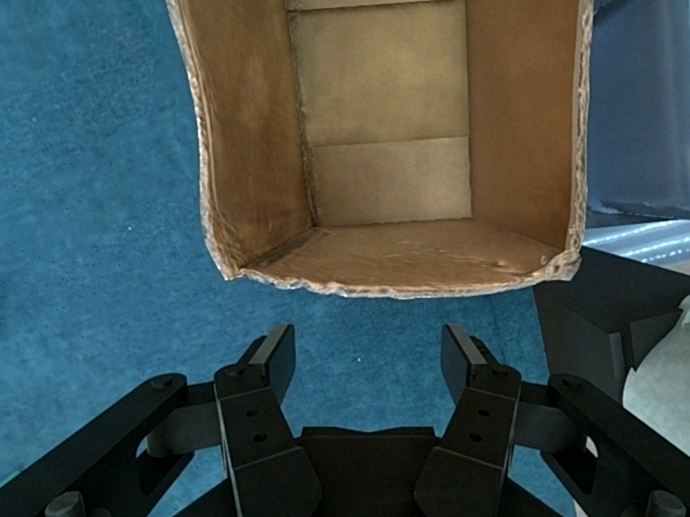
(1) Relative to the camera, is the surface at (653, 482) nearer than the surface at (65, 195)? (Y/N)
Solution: Y
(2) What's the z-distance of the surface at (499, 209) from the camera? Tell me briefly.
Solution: Measured from the camera, the surface at (499, 209) is 0.220 m away.
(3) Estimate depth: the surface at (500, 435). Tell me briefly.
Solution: Measured from the camera, the surface at (500, 435) is 0.069 m away.
